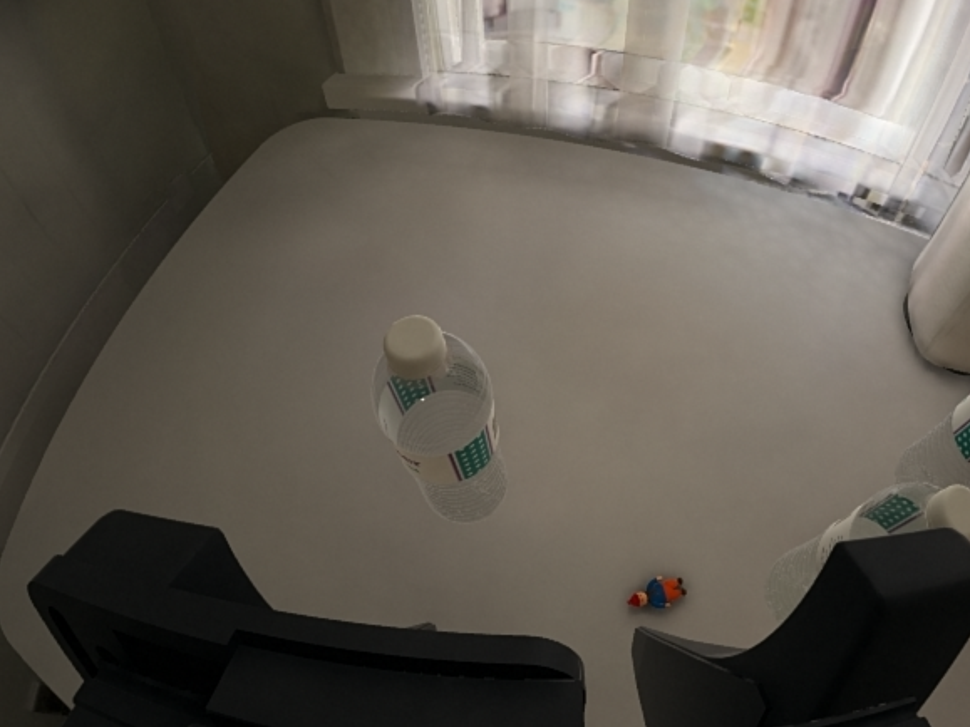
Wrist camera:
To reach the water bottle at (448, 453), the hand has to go left.
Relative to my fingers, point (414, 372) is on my left.
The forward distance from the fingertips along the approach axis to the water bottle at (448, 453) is 4.9 inches.
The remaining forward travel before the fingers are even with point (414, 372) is 4.2 inches.
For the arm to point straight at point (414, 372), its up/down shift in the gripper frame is 1.8 inches up.
